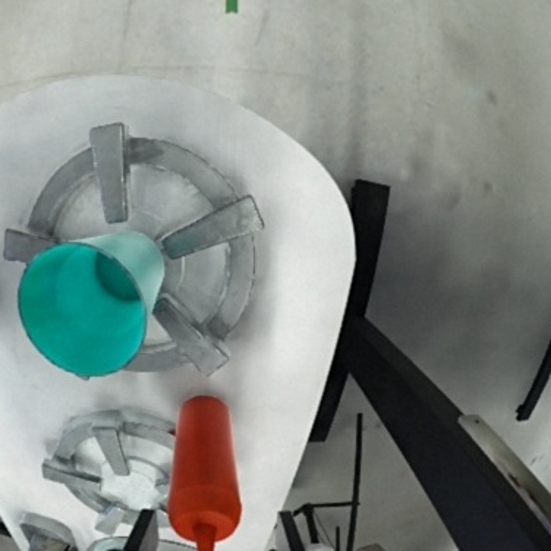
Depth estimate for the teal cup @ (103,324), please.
13.4 centimetres.
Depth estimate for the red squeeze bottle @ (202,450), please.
14.6 centimetres.
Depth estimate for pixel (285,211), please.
17.9 centimetres.
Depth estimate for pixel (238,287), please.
17.3 centimetres.
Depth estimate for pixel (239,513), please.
12.2 centimetres.
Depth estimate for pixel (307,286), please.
19.2 centimetres.
